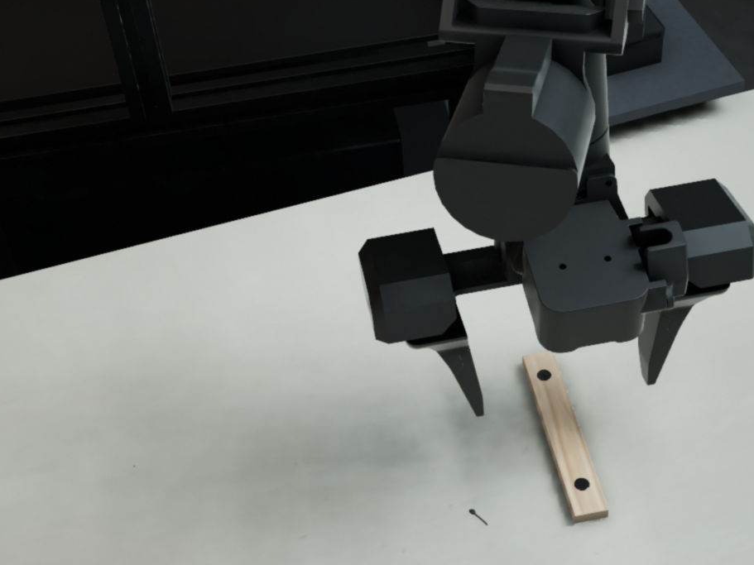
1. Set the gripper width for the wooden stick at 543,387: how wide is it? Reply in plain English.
Probably around 19 mm.
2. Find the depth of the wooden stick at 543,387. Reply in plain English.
Depth: 758 mm.
